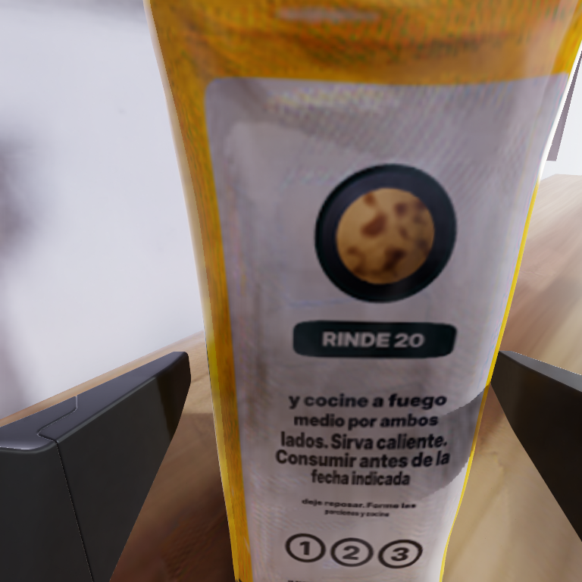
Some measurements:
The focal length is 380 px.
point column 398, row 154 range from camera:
67 millimeters
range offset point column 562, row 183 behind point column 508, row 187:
852 millimeters
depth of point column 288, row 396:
89 millimeters
